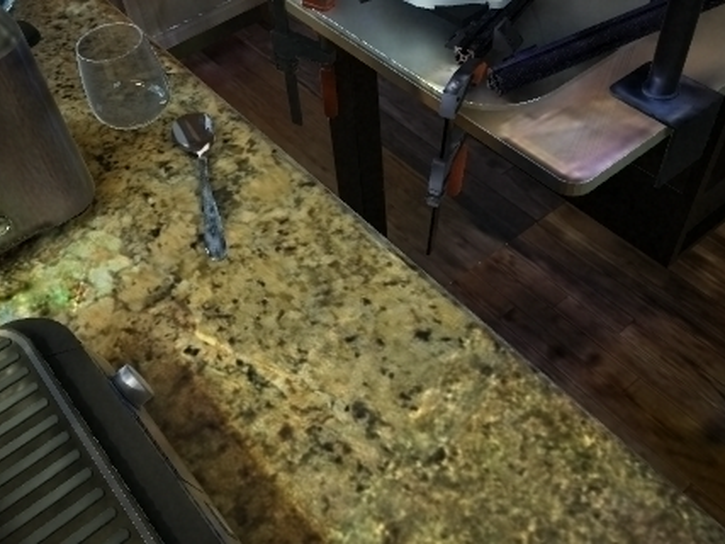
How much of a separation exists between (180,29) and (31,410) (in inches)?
80.29

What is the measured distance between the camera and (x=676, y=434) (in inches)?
58.01

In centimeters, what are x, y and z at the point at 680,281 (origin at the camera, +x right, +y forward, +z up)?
(73.1, 171.1, -2.2)

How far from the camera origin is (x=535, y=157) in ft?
2.428

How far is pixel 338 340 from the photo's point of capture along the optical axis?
0.568 meters

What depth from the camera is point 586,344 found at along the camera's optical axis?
5.314 feet

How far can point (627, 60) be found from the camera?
0.828 meters

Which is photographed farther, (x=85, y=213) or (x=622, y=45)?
(x=622, y=45)

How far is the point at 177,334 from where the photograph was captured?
58.3 cm

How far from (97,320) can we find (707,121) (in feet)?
2.110

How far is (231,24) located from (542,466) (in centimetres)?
229.1

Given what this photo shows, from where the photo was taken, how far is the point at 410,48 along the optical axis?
860mm

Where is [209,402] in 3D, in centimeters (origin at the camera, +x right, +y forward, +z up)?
(-11.4, 54.1, -9.7)

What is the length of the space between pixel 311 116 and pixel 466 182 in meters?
0.538

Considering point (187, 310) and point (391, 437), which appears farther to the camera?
point (187, 310)

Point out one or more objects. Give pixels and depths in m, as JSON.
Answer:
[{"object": "clear wine glass", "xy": [143, 94], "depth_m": 0.713}, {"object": "small silver utensil", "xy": [196, 131], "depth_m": 0.739}]

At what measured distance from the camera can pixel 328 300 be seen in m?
0.594

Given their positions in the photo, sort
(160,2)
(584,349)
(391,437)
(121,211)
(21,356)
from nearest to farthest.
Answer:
1. (21,356)
2. (391,437)
3. (121,211)
4. (584,349)
5. (160,2)
